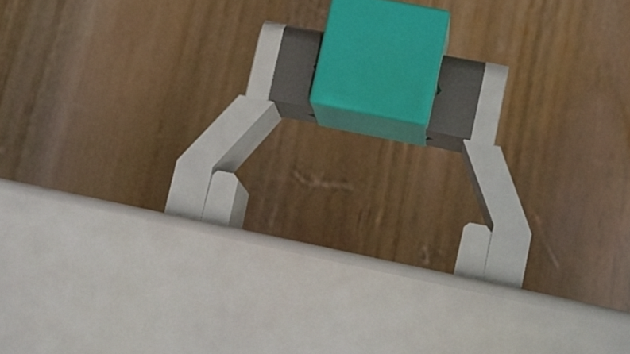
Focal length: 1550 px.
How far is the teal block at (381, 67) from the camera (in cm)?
32.3
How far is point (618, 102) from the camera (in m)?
0.538
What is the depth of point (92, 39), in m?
0.564
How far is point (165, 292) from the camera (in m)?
0.313
